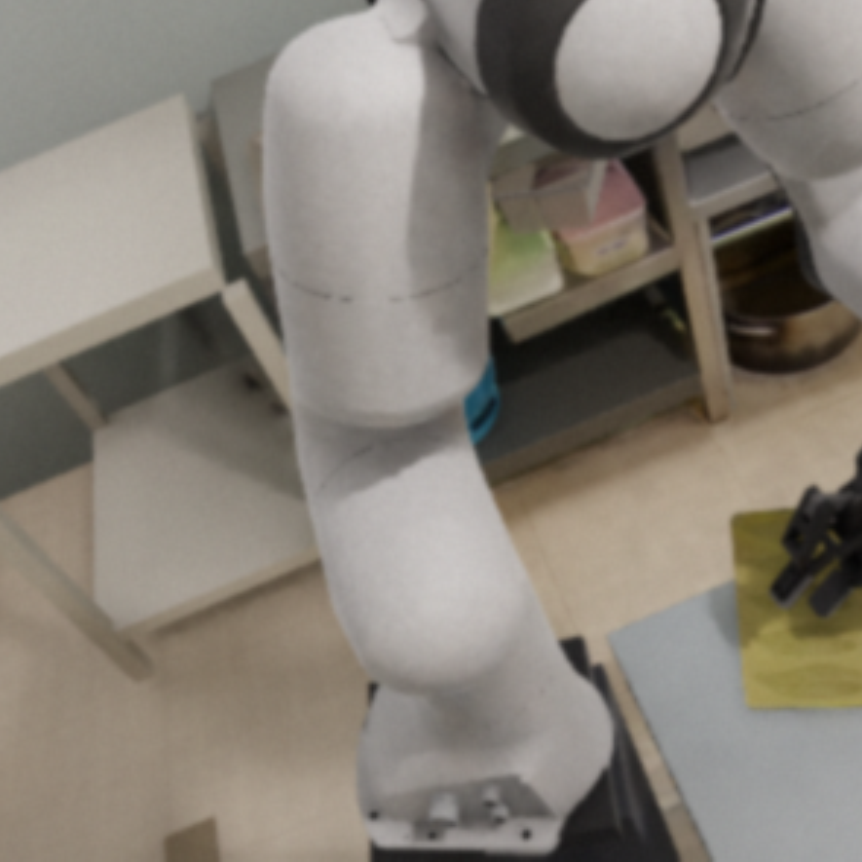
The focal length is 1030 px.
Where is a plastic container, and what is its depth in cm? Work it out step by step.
Location: (591, 246)
Edge pixels: (567, 256), (645, 227)
Size in the image = sqrt((645 - 567)**2 + (256 - 227)**2) = 83 px
Actual size ~ 14.3 cm
Depth = focal length * actual size / size in the image = 1030 * 14.3 / 83 = 177.5 cm
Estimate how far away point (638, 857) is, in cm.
88.3
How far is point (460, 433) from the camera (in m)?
0.638
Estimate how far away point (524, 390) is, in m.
2.111
